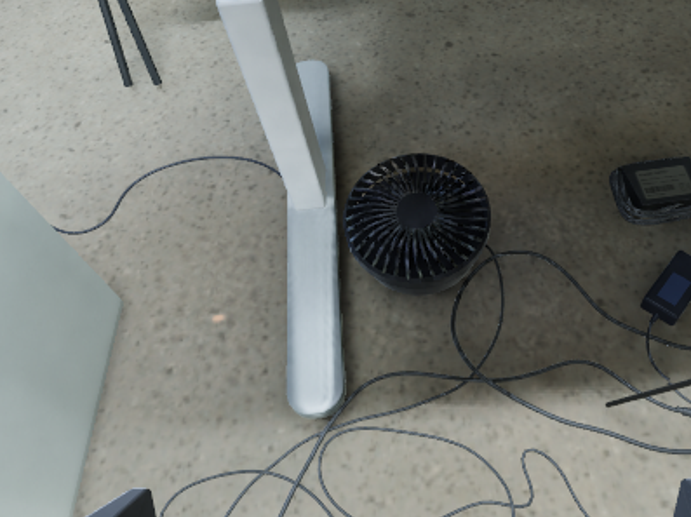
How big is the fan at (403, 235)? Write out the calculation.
True size: about 20.9 cm
Edges: (367, 272), (468, 170)
Size in the image = sqrt((468 - 367)^2 + (272 - 170)^2) = 144 px
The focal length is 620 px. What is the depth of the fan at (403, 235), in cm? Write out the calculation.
Distance from the camera = focal length * true size / size in the image = 620 * 20.9 / 144 = 90.0 cm
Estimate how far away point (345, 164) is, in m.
1.035
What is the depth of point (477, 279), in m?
0.901
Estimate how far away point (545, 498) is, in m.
0.731
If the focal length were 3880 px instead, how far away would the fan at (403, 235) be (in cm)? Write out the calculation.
Distance from the camera = focal length * true size / size in the image = 3880 * 20.9 / 144 = 563.1 cm
